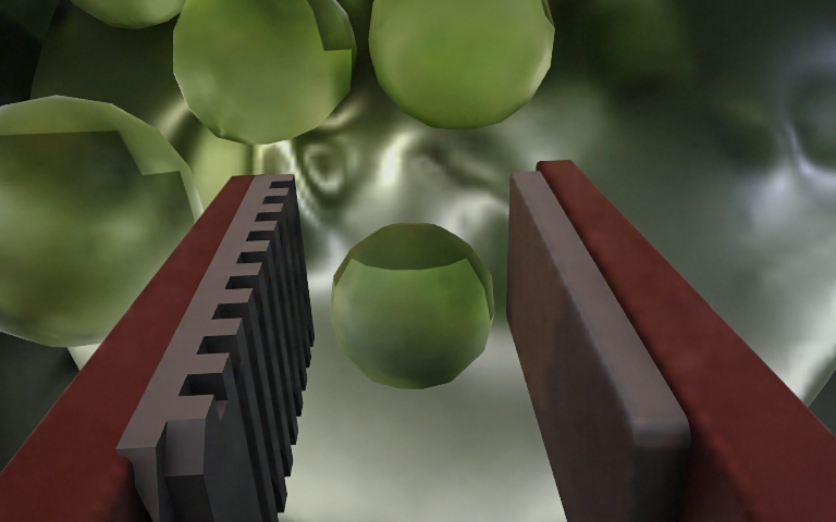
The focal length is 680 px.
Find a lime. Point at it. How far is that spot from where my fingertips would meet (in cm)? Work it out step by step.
Where the fingertips would meet: pixel (406, 252), depth: about 7.5 cm
Lime: pixel (402, 305), depth: about 7.6 cm
Forward = object depth - fingertip depth = 7.6 - 7.5 = 0.1 cm
Right of the fingertips: about 0.0 cm
Down from the fingertips: about 0.6 cm
Straight-line distance = sqrt(forward^2 + right^2 + down^2) = sqrt(0.1^2 + 0.0^2 + 0.6^2) = 0.6 cm
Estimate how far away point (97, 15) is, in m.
0.097
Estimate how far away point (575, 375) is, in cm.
4.7
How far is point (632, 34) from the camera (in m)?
0.092
